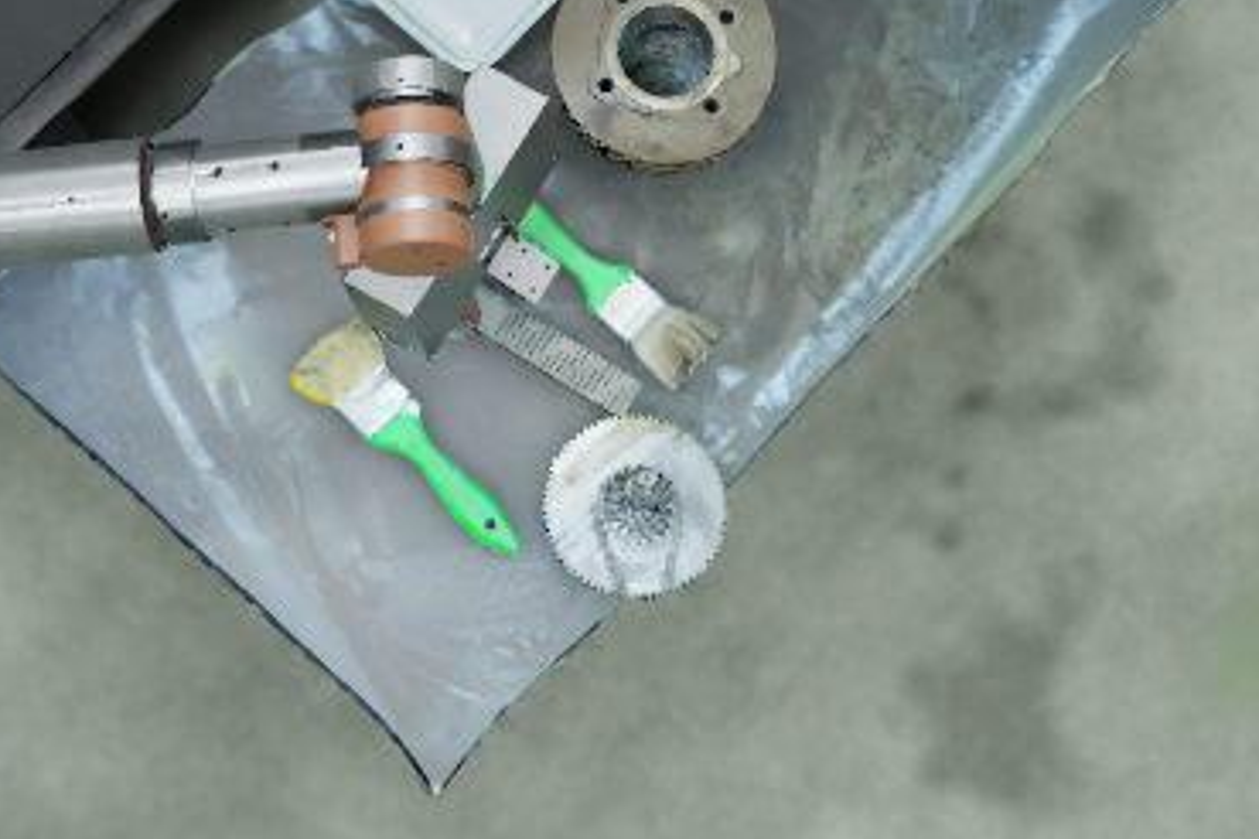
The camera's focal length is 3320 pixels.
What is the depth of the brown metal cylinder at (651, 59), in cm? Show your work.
Physical span ~ 13.3 cm
Endpoints: (549, 59), (777, 59)
Span in the image = 777 - 549 = 228 px
Depth = focal length * physical span / span in the image = 3320 * 13.3 / 228 = 193.7 cm
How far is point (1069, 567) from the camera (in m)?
2.724
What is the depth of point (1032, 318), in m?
2.759
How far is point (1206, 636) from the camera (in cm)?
272.4
